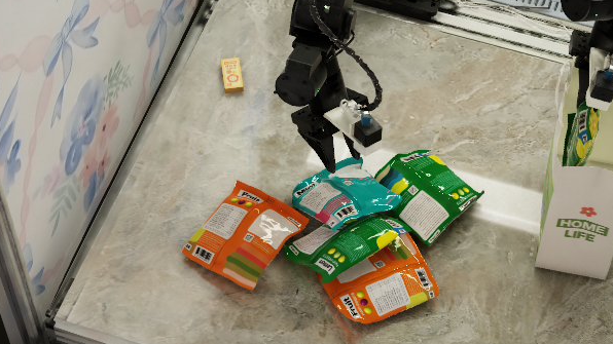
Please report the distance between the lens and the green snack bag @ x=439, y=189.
In this image, the depth of the green snack bag @ x=439, y=189 is roughly 270 centimetres.
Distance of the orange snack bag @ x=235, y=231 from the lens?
The orange snack bag @ x=235, y=231 is at a depth of 266 centimetres.
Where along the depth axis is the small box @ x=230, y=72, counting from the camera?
The image puts the small box @ x=230, y=72 at a depth of 286 centimetres.
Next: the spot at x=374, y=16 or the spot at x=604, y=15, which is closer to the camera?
When the spot at x=374, y=16 and the spot at x=604, y=15 are compared by distance to the camera, the closer is the spot at x=604, y=15.
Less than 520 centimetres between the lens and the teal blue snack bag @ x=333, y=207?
Yes.
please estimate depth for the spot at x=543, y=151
From the lens, the spot at x=543, y=151 is about 278 centimetres away.
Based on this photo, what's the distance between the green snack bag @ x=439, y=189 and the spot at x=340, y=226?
A straight line from the green snack bag @ x=439, y=189 to the spot at x=340, y=226 would be 16 centimetres long.
